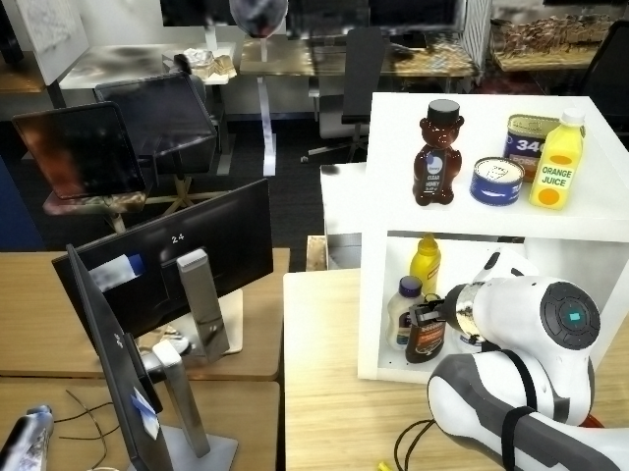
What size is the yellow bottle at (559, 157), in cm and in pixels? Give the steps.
True span ≈ 11.4 cm
Edges: (545, 207), (569, 126)
Span in the image = sqrt((569 - 545)^2 + (207 - 126)^2) = 84 px
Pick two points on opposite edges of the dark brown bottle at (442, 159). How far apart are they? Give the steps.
True span ≈ 6.2 cm
Edges: (414, 158), (461, 161)
Span in the image = sqrt((461 - 414)^2 + (161 - 158)^2) = 47 px
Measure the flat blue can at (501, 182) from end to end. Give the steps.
True span ≈ 6.4 cm
Edges: (472, 176), (520, 186)
Span in the image = sqrt((520 - 472)^2 + (186 - 176)^2) = 49 px
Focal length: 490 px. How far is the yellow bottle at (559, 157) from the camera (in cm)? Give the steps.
Distance from the camera = focal length * true span / span in the image = 490 * 11.4 / 84 = 66.5 cm
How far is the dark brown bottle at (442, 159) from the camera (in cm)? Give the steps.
Distance from the camera = focal length * true span / span in the image = 490 * 6.2 / 47 = 64.6 cm
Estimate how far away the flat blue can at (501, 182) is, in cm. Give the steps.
Distance from the camera = focal length * true span / span in the image = 490 * 6.4 / 49 = 64.0 cm
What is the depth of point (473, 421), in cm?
50.1
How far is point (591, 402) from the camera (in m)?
0.540
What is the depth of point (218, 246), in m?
1.253
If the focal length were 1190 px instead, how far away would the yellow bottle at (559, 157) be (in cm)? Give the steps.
Distance from the camera = focal length * true span / span in the image = 1190 * 11.4 / 84 = 161.5 cm
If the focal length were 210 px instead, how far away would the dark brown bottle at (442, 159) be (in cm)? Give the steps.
Distance from the camera = focal length * true span / span in the image = 210 * 6.2 / 47 = 27.7 cm
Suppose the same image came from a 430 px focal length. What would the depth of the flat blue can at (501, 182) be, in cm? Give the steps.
Distance from the camera = focal length * true span / span in the image = 430 * 6.4 / 49 = 56.2 cm
